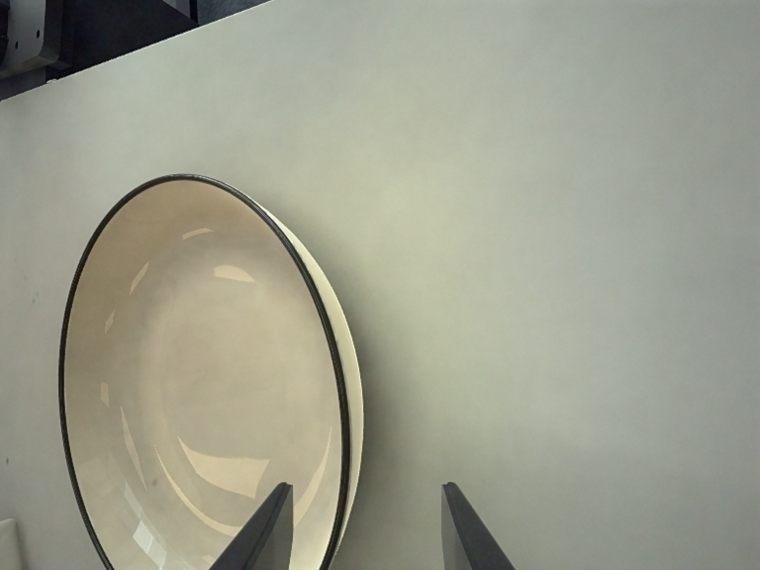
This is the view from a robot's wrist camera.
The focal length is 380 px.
what move, relative to the hand itself, reaches the spot at pixel 374,69
Options: right by 1 mm, up by 126 mm, forward by 70 mm | right by 1 mm, down by 126 mm, forward by 70 mm
right by 1 mm, up by 126 mm, forward by 70 mm
what move, relative to the hand itself, reaches the spot at pixel 493,389
Options: right by 39 mm, up by 12 mm, forward by 44 mm | left by 39 mm, up by 12 mm, forward by 44 mm
right by 39 mm, up by 12 mm, forward by 44 mm
How long is a straight line from the fingertips to the spot at pixel 145,409?
Options: 326 mm | 177 mm
177 mm
